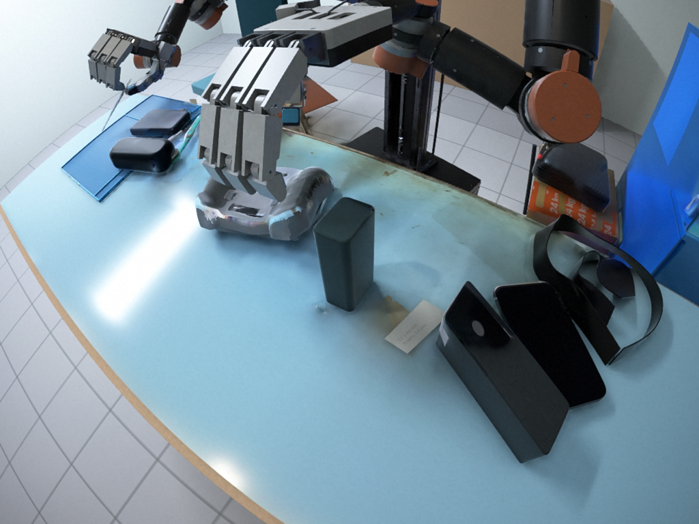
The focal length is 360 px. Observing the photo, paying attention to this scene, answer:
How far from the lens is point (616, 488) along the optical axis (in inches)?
9.59

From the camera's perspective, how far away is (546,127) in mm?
356

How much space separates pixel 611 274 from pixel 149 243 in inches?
24.25

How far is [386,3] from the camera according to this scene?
35.6cm

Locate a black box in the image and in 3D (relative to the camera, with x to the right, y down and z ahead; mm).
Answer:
[515, 430], at (141, 144, 264)

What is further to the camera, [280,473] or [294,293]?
[294,293]

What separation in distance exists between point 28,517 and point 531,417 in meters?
1.80

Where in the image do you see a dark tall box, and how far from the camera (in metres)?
(347,222), 0.299 metres

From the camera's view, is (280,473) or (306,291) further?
(306,291)

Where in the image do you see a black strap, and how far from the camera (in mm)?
(594, 312), 334 mm

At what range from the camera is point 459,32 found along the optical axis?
43.3 centimetres

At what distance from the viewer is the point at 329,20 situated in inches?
11.55

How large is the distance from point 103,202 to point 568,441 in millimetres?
742

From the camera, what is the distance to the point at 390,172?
20.55 inches

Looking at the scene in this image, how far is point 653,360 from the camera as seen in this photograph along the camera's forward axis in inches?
12.59

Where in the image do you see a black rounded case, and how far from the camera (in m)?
(153, 152), 0.522 m

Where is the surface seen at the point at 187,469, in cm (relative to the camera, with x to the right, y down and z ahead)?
(-54.9, 70.4, 100.5)

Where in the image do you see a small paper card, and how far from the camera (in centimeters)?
(410,333), 36.5 centimeters

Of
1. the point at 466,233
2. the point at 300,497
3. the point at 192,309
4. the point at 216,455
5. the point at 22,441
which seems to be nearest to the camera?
the point at 300,497

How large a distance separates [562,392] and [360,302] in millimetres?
233

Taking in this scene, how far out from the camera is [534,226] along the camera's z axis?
1.480ft

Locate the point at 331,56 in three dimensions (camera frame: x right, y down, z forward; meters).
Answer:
(-0.016, -0.183, 0.288)
